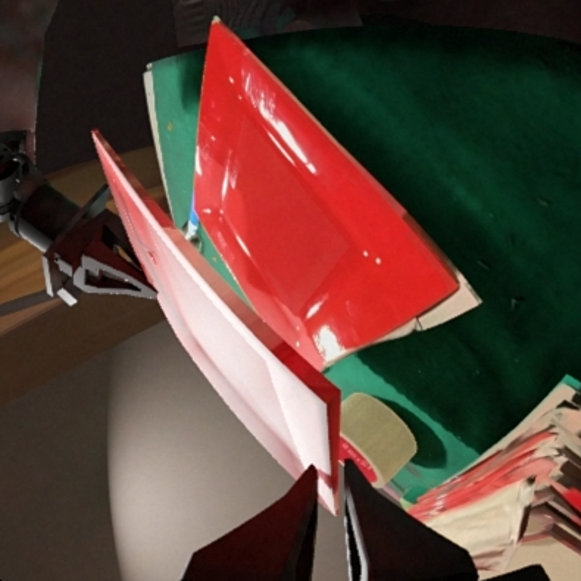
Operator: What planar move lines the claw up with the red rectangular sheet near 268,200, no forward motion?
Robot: 53 millimeters left, 119 millimeters up
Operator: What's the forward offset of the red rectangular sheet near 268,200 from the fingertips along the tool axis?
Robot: About 158 millimeters
